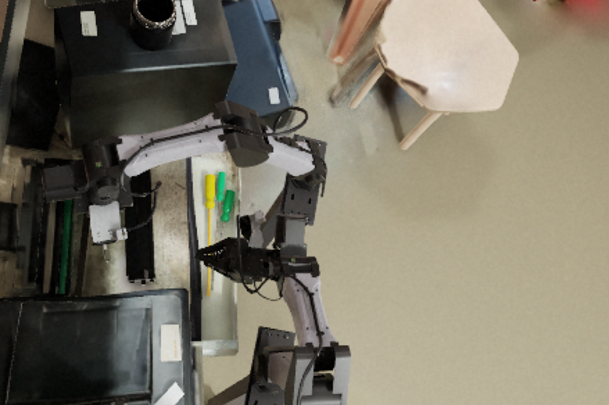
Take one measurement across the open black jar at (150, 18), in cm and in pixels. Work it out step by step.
Physical size ~ 7.5 cm
Edge pixels: (130, 16), (175, 22)
Size in the image = sqrt((175 - 130)**2 + (22 - 16)**2) = 45 px
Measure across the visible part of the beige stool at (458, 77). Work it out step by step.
Physical size ~ 45.3 cm
Edge pixels: (374, 46), (504, 95)
Size in the image = sqrt((504 - 374)**2 + (95 - 46)**2) = 139 px
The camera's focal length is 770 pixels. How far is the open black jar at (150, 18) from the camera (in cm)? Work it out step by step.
Distance from the camera = focal length * physical size / size in the image = 770 * 7.5 / 45 = 128.3 cm
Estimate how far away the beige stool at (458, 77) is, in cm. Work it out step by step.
Distance from the camera = focal length * physical size / size in the image = 770 * 45.3 / 139 = 250.9 cm
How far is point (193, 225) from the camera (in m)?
1.747
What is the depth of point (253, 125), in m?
1.404
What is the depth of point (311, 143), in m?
1.641
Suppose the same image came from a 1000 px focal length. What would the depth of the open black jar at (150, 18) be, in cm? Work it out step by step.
Distance from the camera = focal length * physical size / size in the image = 1000 * 7.5 / 45 = 166.7 cm
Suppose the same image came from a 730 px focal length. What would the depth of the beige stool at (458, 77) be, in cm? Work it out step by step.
Distance from the camera = focal length * physical size / size in the image = 730 * 45.3 / 139 = 237.9 cm
